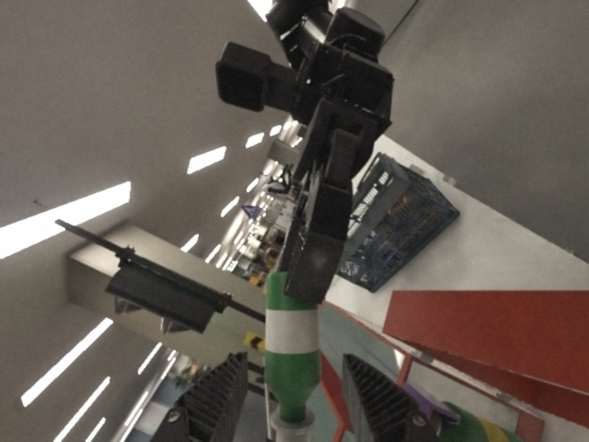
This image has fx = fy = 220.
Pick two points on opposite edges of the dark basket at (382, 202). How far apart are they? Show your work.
Actual span ≈ 33.9 cm
Edge pixels: (358, 286), (422, 175)
Span in the image = sqrt((422 - 358)^2 + (286 - 175)^2) = 128 px
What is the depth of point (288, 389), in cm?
14.0
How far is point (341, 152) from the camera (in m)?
0.168
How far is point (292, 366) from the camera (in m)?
0.143
